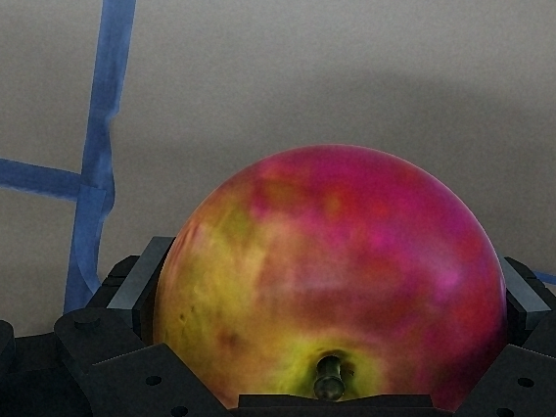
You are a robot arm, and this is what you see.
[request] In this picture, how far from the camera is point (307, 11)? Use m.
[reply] Approx. 0.253 m
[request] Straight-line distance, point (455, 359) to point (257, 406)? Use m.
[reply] Approx. 0.041 m
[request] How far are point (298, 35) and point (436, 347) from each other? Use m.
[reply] Approx. 0.139 m
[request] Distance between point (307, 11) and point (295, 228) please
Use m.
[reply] Approx. 0.129 m
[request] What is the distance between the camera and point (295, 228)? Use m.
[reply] Approx. 0.143 m
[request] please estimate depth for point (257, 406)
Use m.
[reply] Approx. 0.128 m
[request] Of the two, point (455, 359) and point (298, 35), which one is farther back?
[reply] Point (298, 35)
